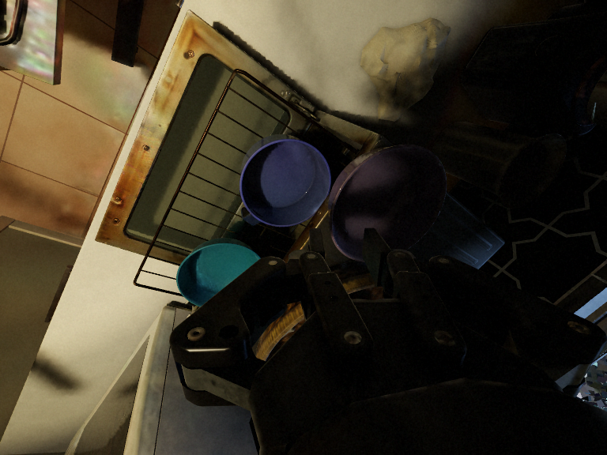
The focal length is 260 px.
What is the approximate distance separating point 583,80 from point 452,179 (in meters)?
0.281

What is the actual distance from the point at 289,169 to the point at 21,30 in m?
0.503

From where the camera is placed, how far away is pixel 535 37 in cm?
39.9

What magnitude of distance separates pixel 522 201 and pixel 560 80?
0.646ft

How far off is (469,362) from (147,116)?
0.408 meters

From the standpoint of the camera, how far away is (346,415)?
0.134ft

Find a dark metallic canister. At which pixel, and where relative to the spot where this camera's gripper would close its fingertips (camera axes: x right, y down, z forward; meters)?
[510,153], offset (0.314, -0.131, 0.251)

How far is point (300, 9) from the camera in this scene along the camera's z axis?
1.247 feet

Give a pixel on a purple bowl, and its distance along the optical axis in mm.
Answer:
(412, 174), 258 mm

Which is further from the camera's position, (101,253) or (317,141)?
(101,253)

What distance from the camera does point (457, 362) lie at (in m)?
0.069

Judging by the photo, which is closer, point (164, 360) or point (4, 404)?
point (164, 360)

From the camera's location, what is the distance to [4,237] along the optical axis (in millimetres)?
1135

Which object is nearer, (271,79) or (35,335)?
(271,79)

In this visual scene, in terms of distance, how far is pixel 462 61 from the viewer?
491 mm

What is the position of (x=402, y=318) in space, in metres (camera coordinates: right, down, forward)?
(0.034, 0.032, 0.090)

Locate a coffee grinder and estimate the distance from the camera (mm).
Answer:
[558, 90], 373 mm

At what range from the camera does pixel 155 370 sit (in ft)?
1.428

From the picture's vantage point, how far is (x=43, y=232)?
125.3 cm

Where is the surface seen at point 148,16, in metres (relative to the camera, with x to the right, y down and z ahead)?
(-0.599, -0.820, 1.003)

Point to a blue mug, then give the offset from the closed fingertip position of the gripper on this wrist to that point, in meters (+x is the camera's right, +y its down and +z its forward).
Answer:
(301, 185), offset (-0.028, -0.067, 0.181)
